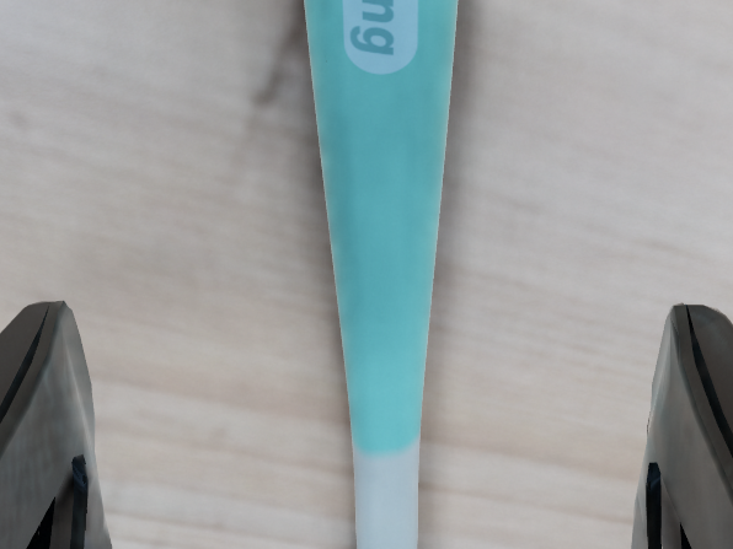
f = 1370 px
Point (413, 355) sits 163 mm from the camera.
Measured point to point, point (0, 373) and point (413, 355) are 73 mm apart.
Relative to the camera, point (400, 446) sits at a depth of 176 mm.
